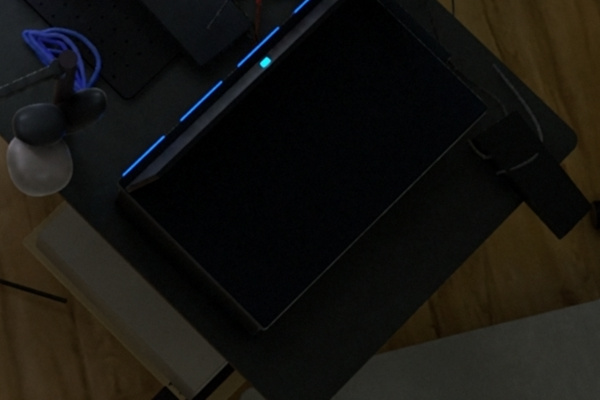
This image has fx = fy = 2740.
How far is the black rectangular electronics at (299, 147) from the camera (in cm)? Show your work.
Physical span ≈ 45.6 cm
Edge pixels: (188, 257), (415, 36)
Span in pixels = √((415 − 188)² + (257 − 36)²) = 317 px
Distance = focal length × physical span / span in pixels = 2740 × 45.6 / 317 = 394.1 cm
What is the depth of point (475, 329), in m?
4.655
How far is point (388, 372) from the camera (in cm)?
461.4
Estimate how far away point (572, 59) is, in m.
4.801
